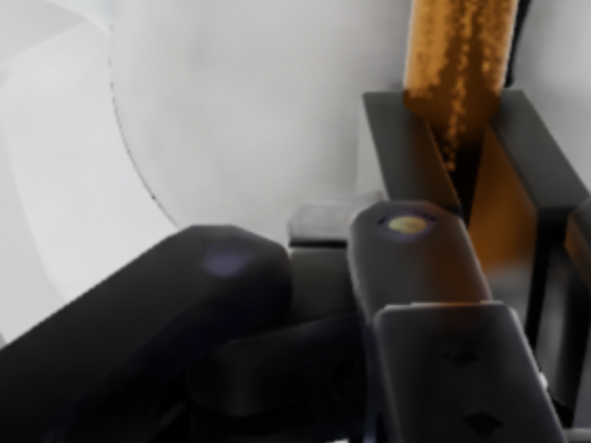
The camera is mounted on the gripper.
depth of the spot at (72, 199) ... 29.7cm
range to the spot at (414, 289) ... 11.3cm
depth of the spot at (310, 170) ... 18.2cm
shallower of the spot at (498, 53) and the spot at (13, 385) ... the spot at (13, 385)
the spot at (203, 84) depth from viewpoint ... 17.3cm
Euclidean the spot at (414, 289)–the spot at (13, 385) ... 3.7cm
